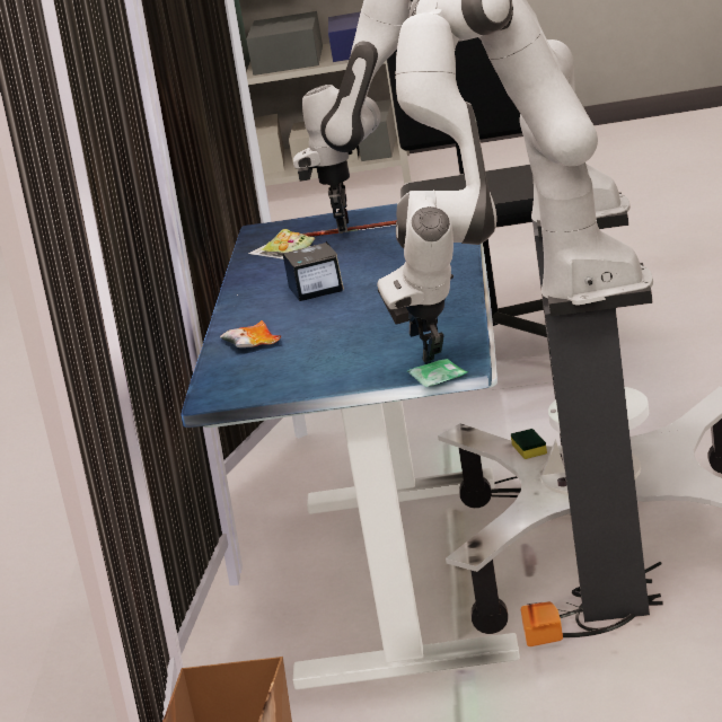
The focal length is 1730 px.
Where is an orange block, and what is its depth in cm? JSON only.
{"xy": [548, 627], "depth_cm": 365.7}
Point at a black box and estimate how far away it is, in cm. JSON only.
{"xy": [306, 266], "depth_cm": 373.3}
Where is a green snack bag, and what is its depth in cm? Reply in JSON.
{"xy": [281, 241], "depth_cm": 409.8}
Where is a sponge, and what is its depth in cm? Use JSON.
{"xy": [529, 442], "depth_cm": 406.5}
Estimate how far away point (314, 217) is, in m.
4.325
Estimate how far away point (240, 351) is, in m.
3.536
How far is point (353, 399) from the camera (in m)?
3.242
